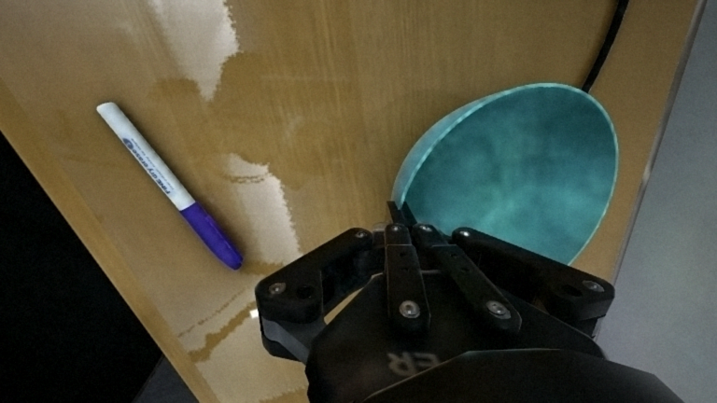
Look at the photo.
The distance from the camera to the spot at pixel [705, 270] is 28.7 centimetres.
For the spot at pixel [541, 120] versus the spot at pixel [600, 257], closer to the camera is the spot at pixel [541, 120].
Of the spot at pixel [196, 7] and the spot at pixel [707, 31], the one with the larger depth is the spot at pixel [707, 31].
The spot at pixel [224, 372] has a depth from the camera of 26.4 centimetres.
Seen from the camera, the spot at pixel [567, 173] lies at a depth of 21.0 centimetres.
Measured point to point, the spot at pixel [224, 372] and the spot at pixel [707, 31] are 58.5 centimetres apart.
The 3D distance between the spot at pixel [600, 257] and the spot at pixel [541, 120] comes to 25.3 centimetres.
